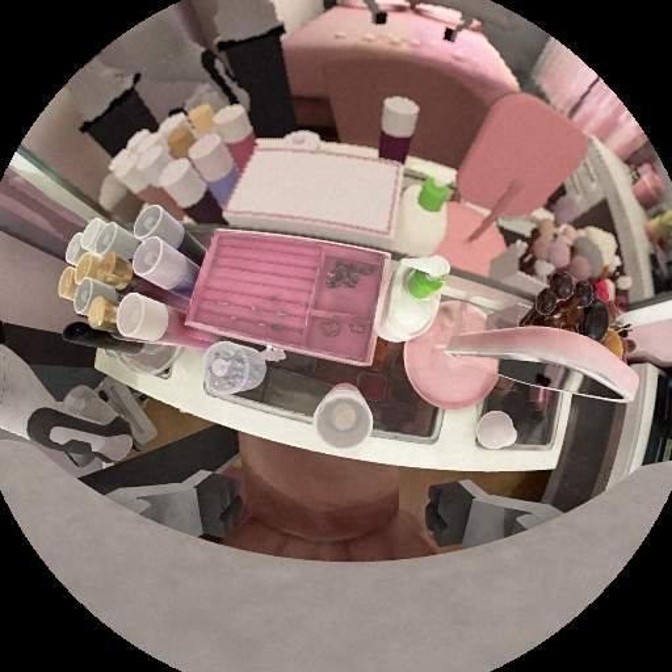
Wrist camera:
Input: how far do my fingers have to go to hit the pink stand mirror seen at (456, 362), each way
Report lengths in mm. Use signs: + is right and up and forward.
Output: 186, 53, 295
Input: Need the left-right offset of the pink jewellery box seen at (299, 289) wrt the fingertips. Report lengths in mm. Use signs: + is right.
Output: -45
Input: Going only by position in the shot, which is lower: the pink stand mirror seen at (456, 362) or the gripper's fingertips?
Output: the gripper's fingertips
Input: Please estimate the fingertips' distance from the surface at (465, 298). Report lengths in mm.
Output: 390
